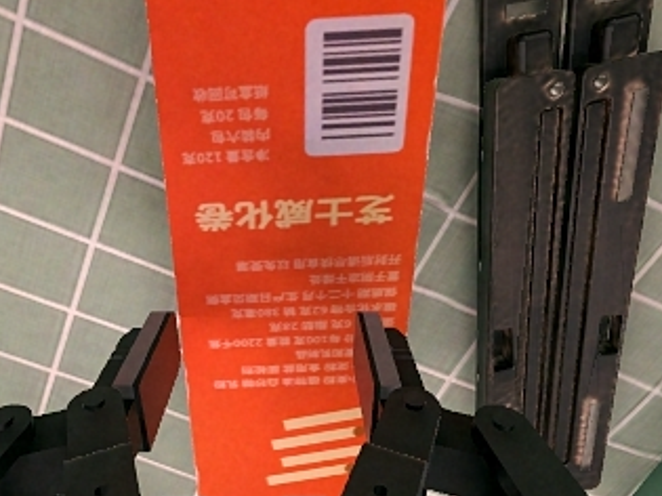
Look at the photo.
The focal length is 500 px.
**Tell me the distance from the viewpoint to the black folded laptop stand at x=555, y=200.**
0.202 meters

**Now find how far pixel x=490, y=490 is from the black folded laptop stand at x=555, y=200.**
0.127 meters

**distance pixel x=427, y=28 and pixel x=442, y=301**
0.129 meters

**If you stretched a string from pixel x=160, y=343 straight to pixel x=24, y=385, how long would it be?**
0.157 meters

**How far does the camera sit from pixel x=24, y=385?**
0.241 meters

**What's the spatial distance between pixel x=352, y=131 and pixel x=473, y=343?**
0.140 meters

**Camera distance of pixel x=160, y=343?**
0.136 meters

